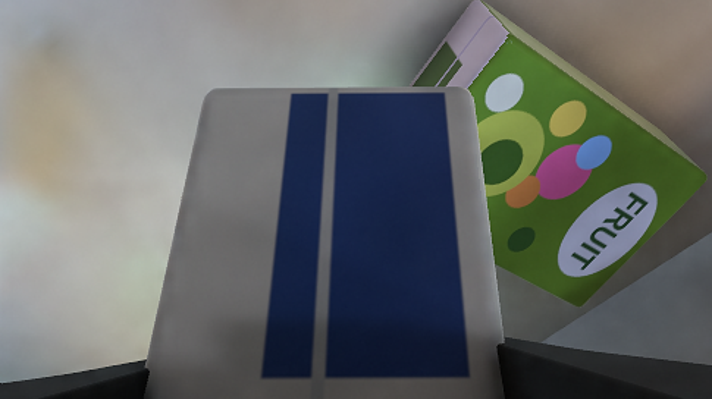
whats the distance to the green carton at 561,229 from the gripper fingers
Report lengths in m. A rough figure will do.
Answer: 0.16 metres
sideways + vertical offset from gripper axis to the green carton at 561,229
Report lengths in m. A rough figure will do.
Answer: 0.07 metres right and 0.02 metres down
